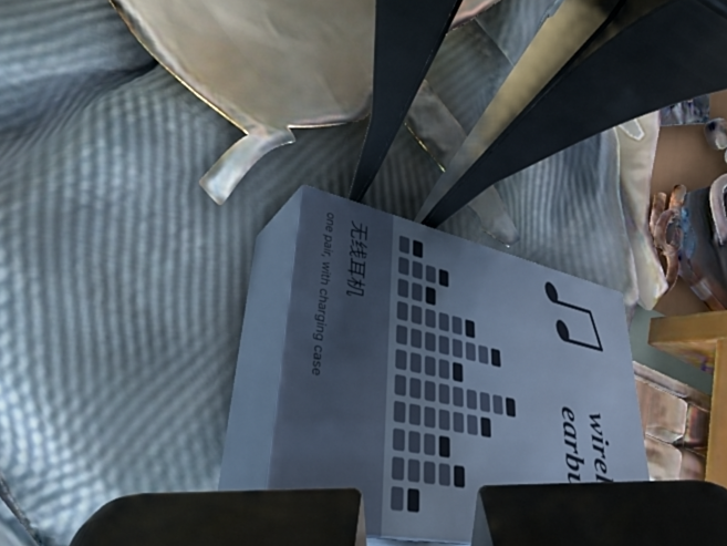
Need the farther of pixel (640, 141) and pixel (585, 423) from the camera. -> pixel (640, 141)
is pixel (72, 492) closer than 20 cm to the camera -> yes
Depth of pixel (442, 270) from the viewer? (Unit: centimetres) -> 16.5 cm
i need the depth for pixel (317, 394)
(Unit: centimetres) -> 13.6 cm
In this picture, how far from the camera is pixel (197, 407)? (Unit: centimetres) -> 16.4 cm
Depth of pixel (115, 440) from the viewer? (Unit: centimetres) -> 15.6 cm
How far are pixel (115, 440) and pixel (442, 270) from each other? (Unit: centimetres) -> 8.7 cm
